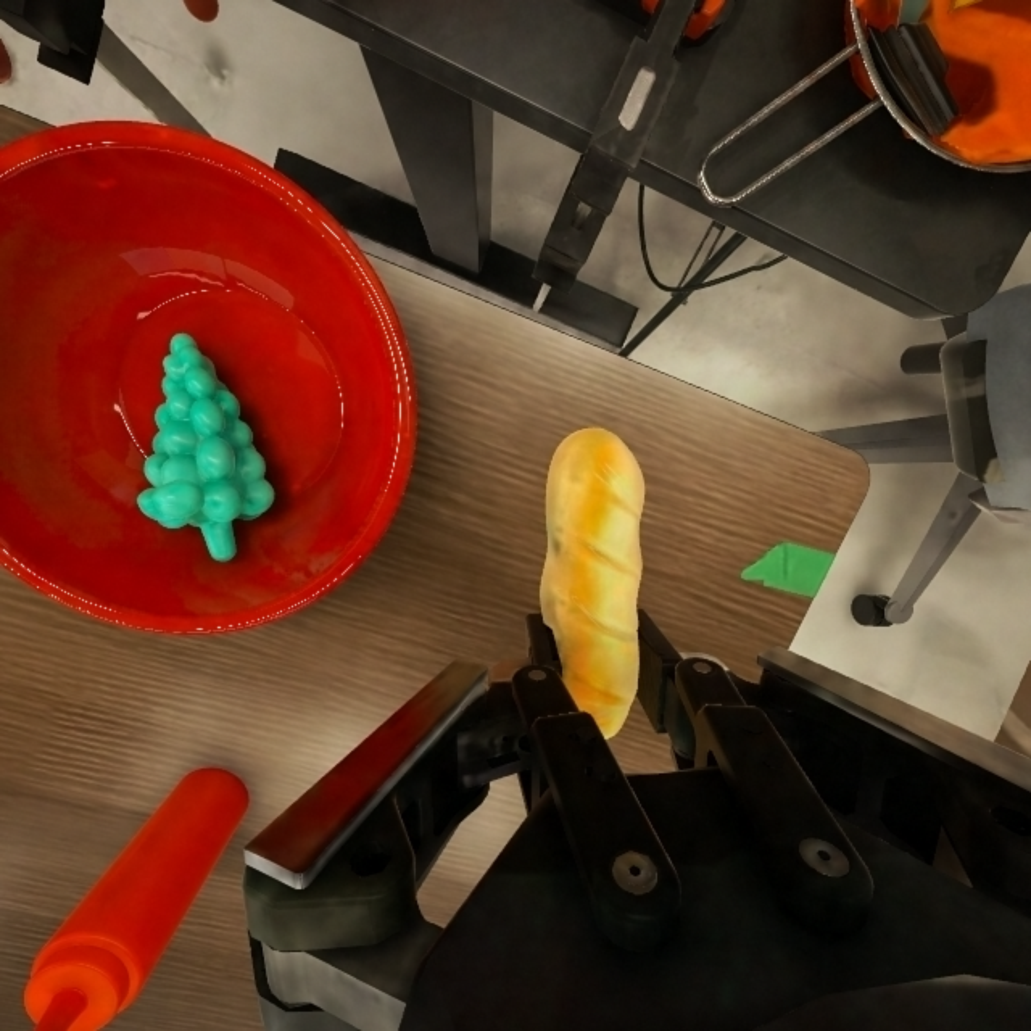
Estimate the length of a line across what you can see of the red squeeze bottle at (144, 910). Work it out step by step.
True span ≈ 3.4 cm
Opposite edges: (103, 876), (173, 934)
Span in the image = √((173 - 103)² + (934 - 876)²) = 91 px
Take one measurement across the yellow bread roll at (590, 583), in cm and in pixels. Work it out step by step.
True span ≈ 2.9 cm
Opposite edges: (541, 581), (639, 585)
Span in the image = √((639 - 541)² + (585 - 581)²) = 98 px
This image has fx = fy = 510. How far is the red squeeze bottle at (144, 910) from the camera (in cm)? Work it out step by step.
Distance from the camera = focal length · true span / span in the image = 510 · 3.4 / 91 = 19.1 cm
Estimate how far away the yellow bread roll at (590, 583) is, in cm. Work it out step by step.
Distance from the camera = focal length · true span / span in the image = 510 · 2.9 / 98 = 15.1 cm
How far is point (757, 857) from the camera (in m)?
0.07
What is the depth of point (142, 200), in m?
0.17
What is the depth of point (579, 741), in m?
0.09
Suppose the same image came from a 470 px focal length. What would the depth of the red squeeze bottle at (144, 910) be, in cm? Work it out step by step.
Distance from the camera = focal length · true span / span in the image = 470 · 3.4 / 91 = 17.6 cm
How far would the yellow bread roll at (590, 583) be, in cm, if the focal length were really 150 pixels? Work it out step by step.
Distance from the camera = focal length · true span / span in the image = 150 · 2.9 / 98 = 4.4 cm
